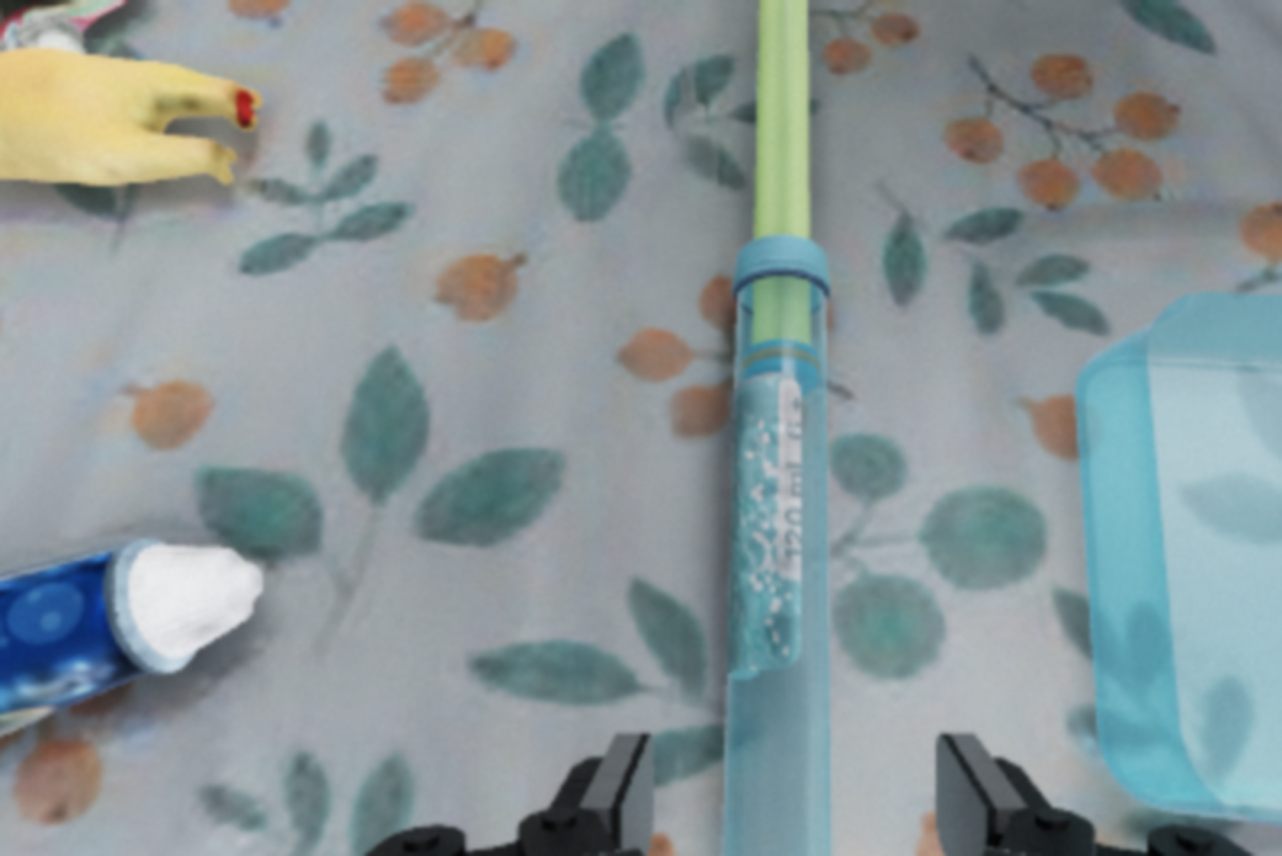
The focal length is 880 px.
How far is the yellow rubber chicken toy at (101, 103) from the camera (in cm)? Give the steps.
Actual size ≈ 3.9 cm
Edges: (96, 185), (104, 58)
Apparent size = sqrt((104 - 96)^2 + (185 - 58)^2) = 127 px
Distance = focal length * actual size / apparent size = 880 * 3.9 / 127 = 27.0 cm
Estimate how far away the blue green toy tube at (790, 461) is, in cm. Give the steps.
Actual size ≈ 2.6 cm
Edges: (730, 461), (826, 461)
Apparent size = 826 - 730 = 96 px
Distance = focal length * actual size / apparent size = 880 * 2.6 / 96 = 23.8 cm
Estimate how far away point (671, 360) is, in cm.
27.9
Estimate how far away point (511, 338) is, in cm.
28.1
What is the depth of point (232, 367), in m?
0.277
